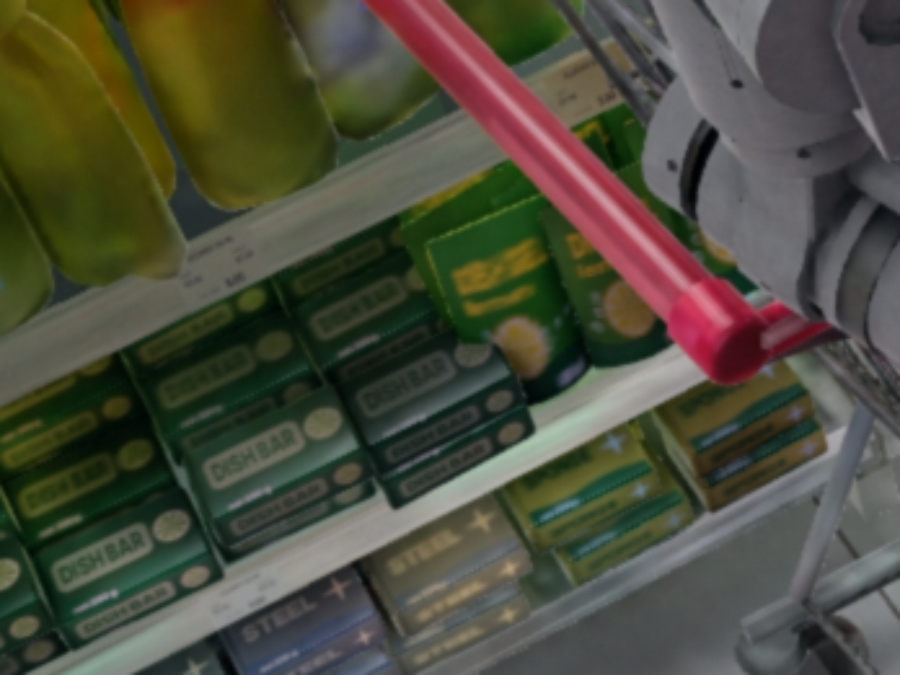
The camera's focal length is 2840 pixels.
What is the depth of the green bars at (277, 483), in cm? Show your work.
Actual span ≈ 7.7 cm
Opposite edges: (249, 422), (299, 530)
Span in the image = sqrt((299 - 249)^2 + (530 - 422)^2) = 119 px
Distance from the camera = focal length * actual span / span in the image = 2840 * 7.7 / 119 = 183.8 cm
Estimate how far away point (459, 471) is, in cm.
182.3
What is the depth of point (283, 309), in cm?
188.0
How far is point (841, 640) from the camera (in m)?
1.962
